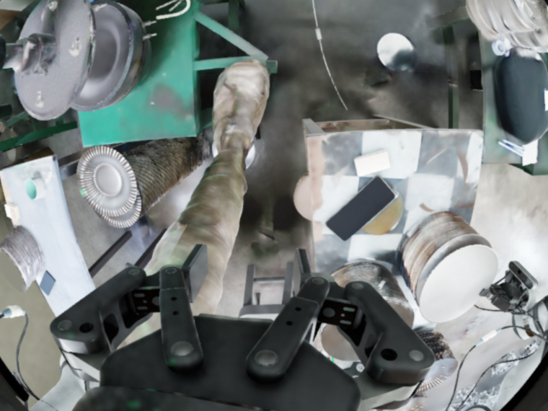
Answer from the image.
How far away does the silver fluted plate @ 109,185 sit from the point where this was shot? 635 millimeters
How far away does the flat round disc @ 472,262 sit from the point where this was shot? 430 millimeters
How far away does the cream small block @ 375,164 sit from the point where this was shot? 500 millimeters
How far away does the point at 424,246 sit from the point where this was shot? 505 millimeters
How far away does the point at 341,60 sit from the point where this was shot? 1081 millimeters
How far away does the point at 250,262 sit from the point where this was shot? 1599 millimeters
